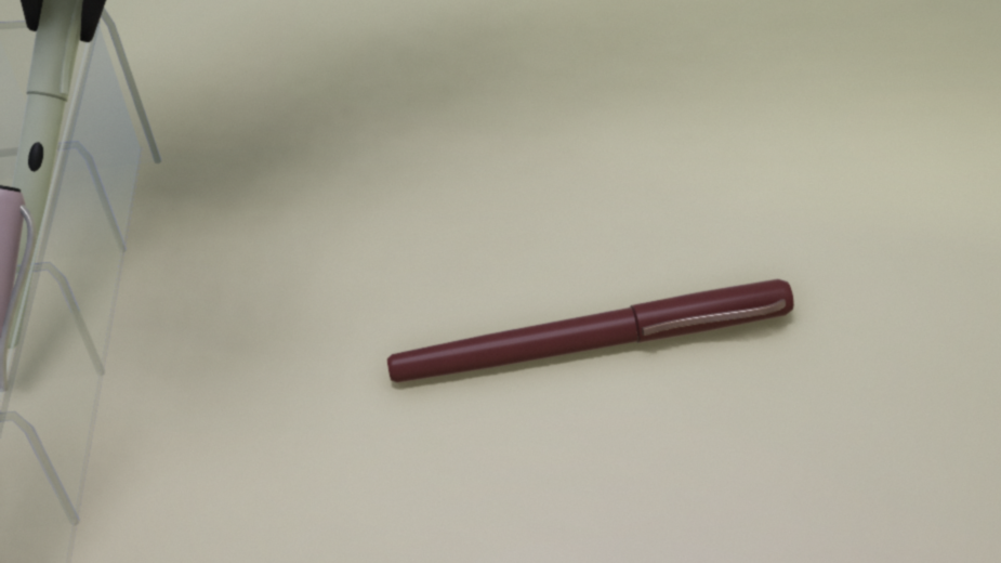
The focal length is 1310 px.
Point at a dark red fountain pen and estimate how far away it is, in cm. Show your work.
Location: (742, 311)
Opposite edges: (388, 368), (793, 295)
Size in the image = sqrt((793 - 388)^2 + (368 - 295)^2) = 412 px
Physical size: about 13.9 cm
Depth = focal length * physical size / size in the image = 1310 * 13.9 / 412 = 44.2 cm
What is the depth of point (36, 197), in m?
0.435
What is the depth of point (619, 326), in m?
0.444
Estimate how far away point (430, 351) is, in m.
0.440
